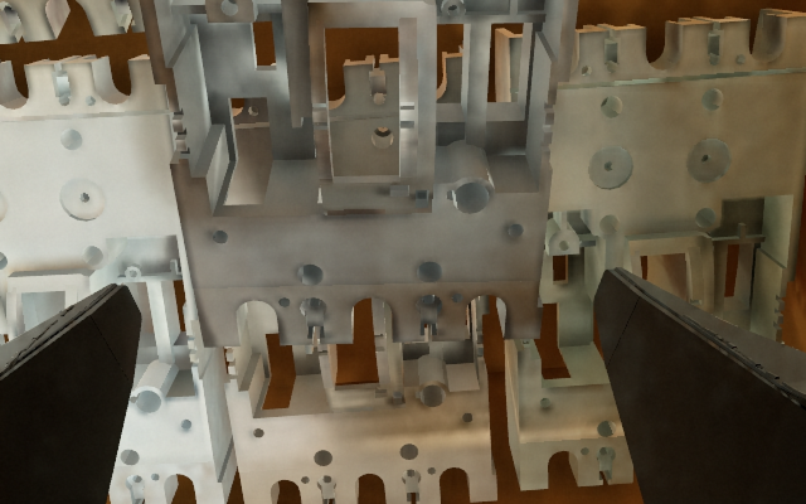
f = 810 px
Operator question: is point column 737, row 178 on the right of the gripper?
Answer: yes
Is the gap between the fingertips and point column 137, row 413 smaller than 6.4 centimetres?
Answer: no
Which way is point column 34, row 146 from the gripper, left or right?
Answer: left
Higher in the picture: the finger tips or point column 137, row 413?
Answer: the finger tips
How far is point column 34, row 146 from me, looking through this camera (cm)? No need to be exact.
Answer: 20 centimetres
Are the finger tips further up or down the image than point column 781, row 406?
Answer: up
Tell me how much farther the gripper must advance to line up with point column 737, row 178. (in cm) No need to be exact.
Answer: 5 centimetres
